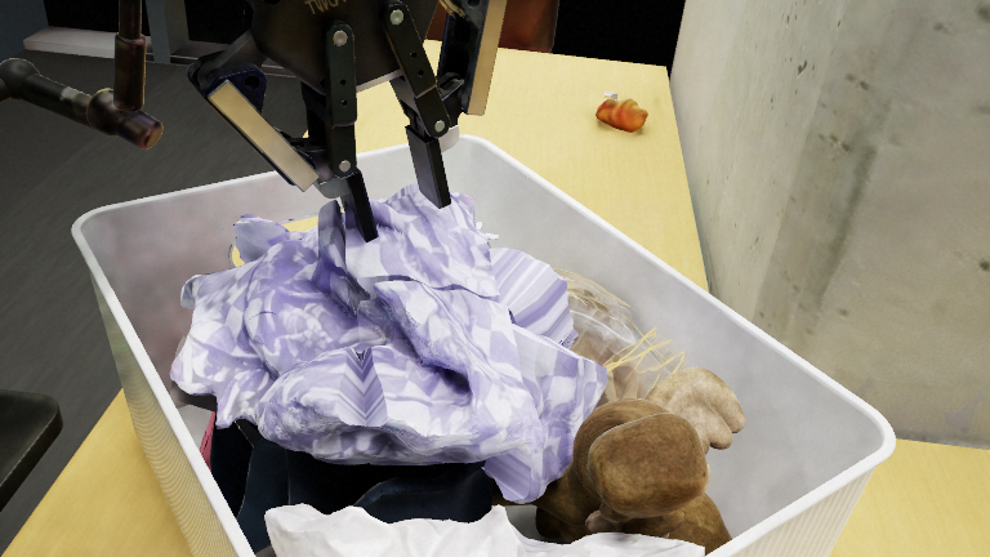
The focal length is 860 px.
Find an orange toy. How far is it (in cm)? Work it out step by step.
Position in the image: (632, 112)
Edge pixels: (602, 103), (644, 124)
Span in pixels = √((644 − 602)² + (124 − 103)²) = 47 px
Real span ≈ 5.9 cm
Distance from the camera = focal length × real span / span in pixels = 860 × 5.9 / 47 = 108.0 cm
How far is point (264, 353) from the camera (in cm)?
39.6
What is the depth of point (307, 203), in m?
0.60
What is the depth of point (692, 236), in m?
0.88
